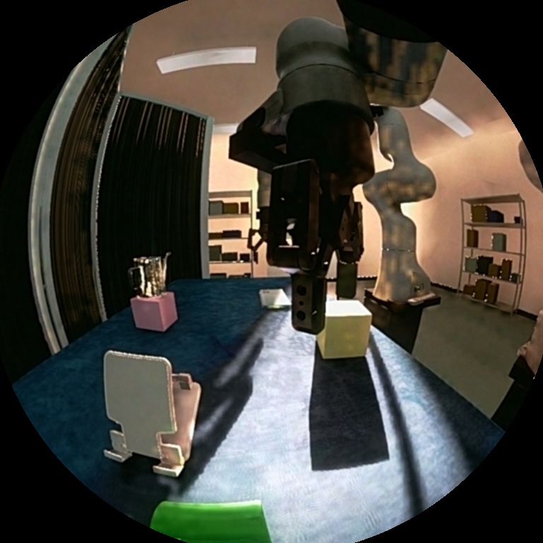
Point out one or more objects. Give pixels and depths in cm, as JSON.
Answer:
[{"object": "silver metal pouring kettle", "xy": [151, 283], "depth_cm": 34.0}, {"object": "pink block", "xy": [160, 308], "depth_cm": 33.7}, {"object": "yellow cube", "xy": [353, 337], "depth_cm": 25.9}, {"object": "stand", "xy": [149, 424], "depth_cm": 9.6}, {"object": "thin rectangular slab", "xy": [271, 295], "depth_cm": 57.9}]

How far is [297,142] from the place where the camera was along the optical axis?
0.12 metres

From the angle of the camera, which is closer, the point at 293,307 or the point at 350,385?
the point at 293,307

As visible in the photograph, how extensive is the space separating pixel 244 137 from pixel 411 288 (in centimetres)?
52.5

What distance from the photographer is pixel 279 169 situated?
0.10 m

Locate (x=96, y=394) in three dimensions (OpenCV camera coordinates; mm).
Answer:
(-220, 154, 139)

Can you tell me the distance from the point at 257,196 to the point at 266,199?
0.128ft

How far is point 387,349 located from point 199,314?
16.06 inches

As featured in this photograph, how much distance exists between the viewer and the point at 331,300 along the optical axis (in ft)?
1.82

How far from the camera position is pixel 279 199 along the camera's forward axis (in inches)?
3.87

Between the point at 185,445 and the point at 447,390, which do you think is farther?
the point at 447,390

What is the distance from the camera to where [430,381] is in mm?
170

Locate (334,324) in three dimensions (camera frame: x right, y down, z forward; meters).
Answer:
(0.089, 0.074, 0.259)

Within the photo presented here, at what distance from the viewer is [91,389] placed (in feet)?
0.47

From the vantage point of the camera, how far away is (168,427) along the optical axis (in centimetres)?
9.8

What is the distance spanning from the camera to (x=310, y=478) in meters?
0.09

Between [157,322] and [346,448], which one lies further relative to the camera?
[157,322]

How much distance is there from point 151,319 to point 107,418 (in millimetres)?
242
